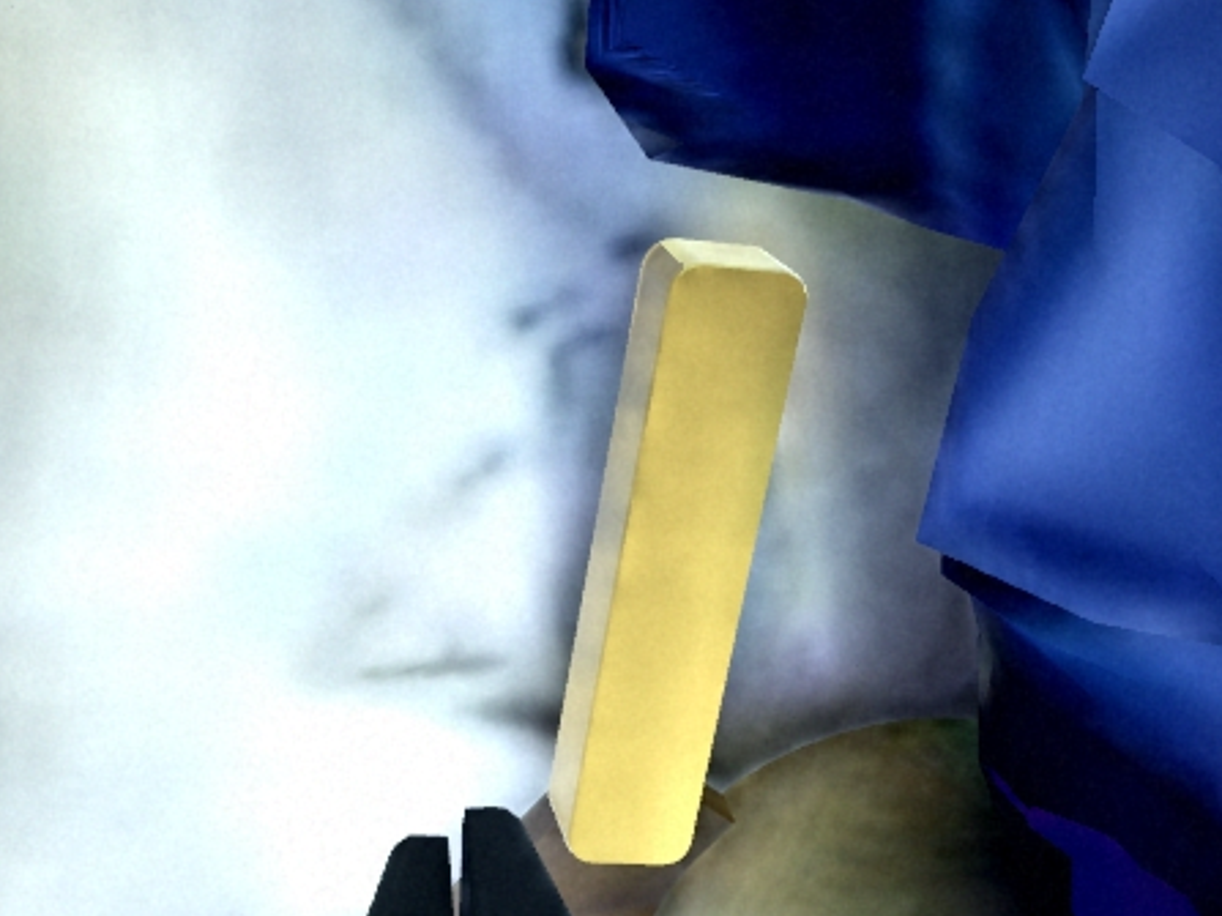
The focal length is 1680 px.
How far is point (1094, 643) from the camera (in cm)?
19.3
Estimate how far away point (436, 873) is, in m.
0.10
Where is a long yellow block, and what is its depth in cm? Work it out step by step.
Pixel: (744, 348)
Opposite edges: (593, 540), (748, 568)
Span in the image = sqrt((748 - 593)^2 + (568 - 540)^2) = 158 px
True span ≈ 2.1 cm
Depth = focal length * true span / span in the image = 1680 * 2.1 / 158 = 22.3 cm
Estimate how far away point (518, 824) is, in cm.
10.1
